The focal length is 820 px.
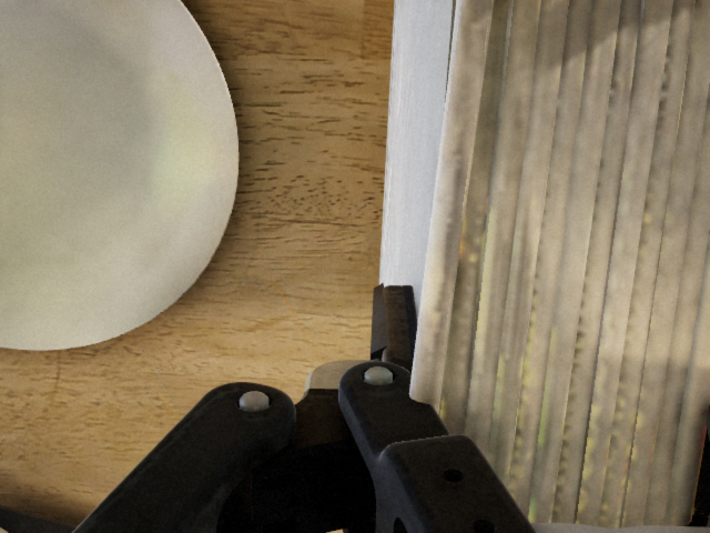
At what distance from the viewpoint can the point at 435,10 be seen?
0.139 meters

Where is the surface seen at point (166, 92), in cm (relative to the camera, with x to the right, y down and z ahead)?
(-7.1, -6.6, 30.9)

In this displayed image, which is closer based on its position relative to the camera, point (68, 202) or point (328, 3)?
point (328, 3)

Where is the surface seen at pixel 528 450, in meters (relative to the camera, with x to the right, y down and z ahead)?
(0.026, 0.027, 0.121)

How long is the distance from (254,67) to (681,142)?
0.756 feet

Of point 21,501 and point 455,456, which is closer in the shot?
point 455,456

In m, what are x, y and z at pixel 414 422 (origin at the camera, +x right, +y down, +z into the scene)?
(0.008, 0.021, 0.112)

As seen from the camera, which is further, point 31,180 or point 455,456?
point 31,180

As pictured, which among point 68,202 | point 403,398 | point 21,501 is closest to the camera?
point 403,398

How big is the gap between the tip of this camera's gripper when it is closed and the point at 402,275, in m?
0.032

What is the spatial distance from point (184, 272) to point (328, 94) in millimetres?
91

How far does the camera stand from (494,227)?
0.360 feet

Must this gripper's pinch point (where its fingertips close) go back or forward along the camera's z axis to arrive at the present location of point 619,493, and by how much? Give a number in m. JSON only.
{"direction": "back", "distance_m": 0.045}

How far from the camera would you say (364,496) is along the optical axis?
0.402 ft

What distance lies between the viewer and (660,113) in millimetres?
106

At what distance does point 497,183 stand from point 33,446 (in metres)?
0.332

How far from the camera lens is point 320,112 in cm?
32.1

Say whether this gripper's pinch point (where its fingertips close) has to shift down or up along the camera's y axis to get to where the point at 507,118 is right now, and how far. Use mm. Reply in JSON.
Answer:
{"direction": "up", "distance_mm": 31}

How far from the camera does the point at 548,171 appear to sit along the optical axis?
10.8 centimetres

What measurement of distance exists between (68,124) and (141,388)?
4.79 inches

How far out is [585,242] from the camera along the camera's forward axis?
4.35 inches

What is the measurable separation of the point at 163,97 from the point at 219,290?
8.5 cm

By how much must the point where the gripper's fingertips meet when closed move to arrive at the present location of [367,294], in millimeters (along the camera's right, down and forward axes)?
(-26, 0, 181)

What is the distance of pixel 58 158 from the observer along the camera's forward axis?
32.1cm

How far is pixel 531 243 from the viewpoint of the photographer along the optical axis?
11.0 cm

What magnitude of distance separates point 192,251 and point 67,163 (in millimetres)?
60

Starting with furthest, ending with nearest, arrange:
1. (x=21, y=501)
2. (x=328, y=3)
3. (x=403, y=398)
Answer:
(x=21, y=501) > (x=328, y=3) > (x=403, y=398)
